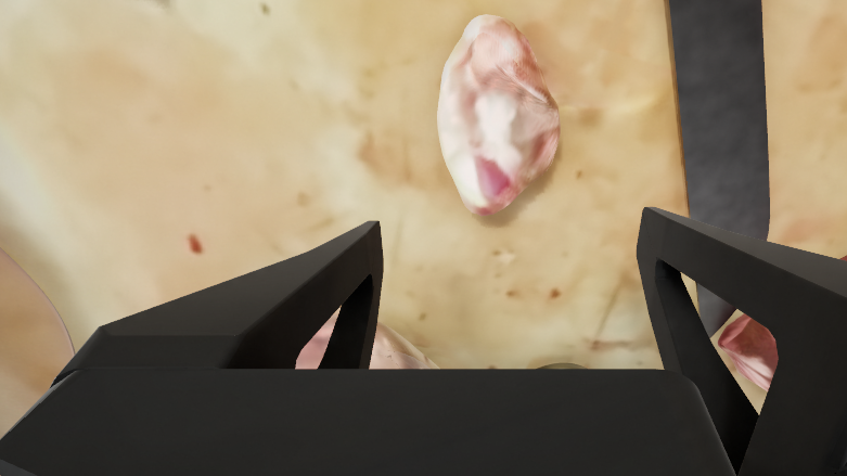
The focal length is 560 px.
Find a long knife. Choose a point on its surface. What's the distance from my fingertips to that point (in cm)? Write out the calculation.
Where the fingertips would meet: at (510, 236), depth: about 14.1 cm
Long knife: at (723, 99), depth: about 18.3 cm
Forward = object depth - fingertip depth = 18.3 - 14.1 = 4.2 cm
Right of the fingertips: about 7.2 cm
Down from the fingertips: about -4.1 cm
Straight-line distance = sqrt(forward^2 + right^2 + down^2) = sqrt(4.2^2 + 7.2^2 + (-4.1)^2) = 9.3 cm
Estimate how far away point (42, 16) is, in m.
0.175
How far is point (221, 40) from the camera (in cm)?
17.8
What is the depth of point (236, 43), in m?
0.179
